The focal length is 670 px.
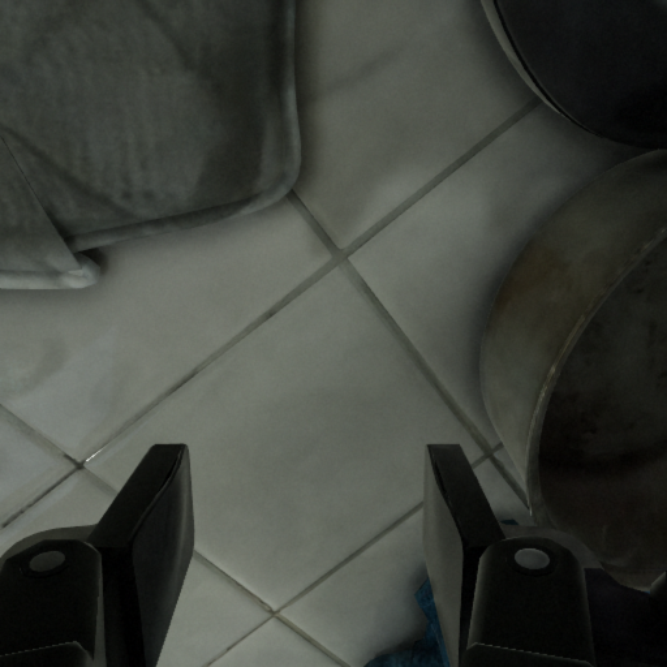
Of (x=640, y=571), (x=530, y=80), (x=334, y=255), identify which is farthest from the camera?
(x=640, y=571)

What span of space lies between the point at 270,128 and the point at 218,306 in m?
0.060

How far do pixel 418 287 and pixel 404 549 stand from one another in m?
0.121

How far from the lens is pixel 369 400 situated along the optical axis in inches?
9.71

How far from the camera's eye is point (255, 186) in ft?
0.625

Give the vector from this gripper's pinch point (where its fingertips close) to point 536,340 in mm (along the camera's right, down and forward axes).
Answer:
(67, -27, 77)

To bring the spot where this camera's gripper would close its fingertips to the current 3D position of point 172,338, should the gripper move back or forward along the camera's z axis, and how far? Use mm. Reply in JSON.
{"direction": "forward", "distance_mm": 86}

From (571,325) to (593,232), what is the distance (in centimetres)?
3.3

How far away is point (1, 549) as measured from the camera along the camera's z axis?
0.762 ft

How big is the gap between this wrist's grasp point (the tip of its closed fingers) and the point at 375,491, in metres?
0.145

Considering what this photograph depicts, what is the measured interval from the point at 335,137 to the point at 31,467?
0.145m

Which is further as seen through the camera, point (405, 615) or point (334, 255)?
point (405, 615)

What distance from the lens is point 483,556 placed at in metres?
0.082

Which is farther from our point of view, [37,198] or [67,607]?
[37,198]

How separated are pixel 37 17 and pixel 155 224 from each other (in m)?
0.058

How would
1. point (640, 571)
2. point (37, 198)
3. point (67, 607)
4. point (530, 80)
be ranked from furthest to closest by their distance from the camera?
point (640, 571) > point (530, 80) > point (37, 198) > point (67, 607)

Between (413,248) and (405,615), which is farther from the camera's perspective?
(405,615)

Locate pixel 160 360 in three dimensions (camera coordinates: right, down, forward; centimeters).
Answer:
(-5.6, 0.9, 21.7)

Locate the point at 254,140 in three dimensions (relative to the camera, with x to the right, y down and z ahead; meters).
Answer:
(-0.021, -0.052, 0.182)

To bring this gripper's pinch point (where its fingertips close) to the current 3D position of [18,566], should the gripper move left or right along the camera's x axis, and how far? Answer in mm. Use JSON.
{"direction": "left", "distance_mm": 32}

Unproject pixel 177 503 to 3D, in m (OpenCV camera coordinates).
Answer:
(-0.025, 0.027, 0.107)

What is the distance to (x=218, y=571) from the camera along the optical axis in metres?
0.264

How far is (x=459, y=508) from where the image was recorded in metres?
0.097

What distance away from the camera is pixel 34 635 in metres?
0.066

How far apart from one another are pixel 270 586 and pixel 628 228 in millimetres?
192

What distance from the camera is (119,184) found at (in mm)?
177

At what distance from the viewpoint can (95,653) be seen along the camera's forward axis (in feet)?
0.215
